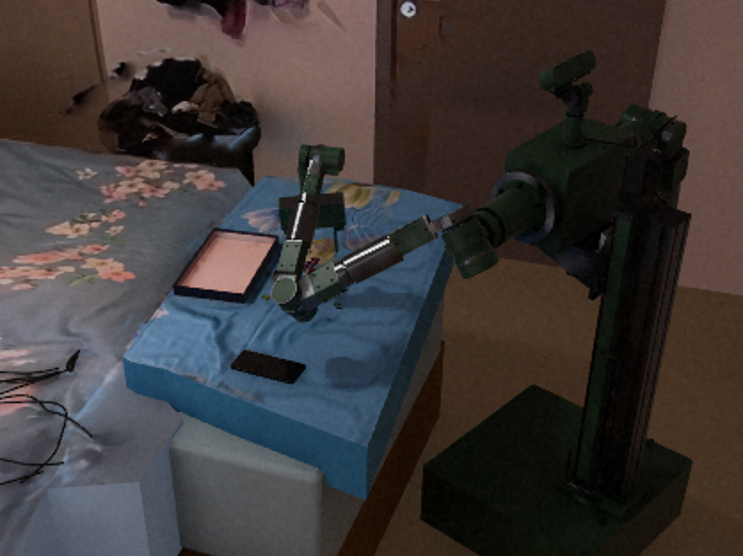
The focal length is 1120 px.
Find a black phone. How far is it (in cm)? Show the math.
Pixel: (260, 363)
Opposite edges: (236, 358), (300, 374)
Apparent span = √((300 - 236)² + (374 - 358)²) = 66 px
Real span ≈ 15.9 cm
Depth = focal length · real span / apparent span = 1120 · 15.9 / 66 = 269.8 cm
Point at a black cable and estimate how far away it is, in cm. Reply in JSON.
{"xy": [73, 357], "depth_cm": 273.7}
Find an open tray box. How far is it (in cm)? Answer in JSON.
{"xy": [224, 274], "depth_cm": 292.6}
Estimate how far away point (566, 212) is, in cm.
245.7
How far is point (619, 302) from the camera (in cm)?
253.9
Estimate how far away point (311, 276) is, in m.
2.456
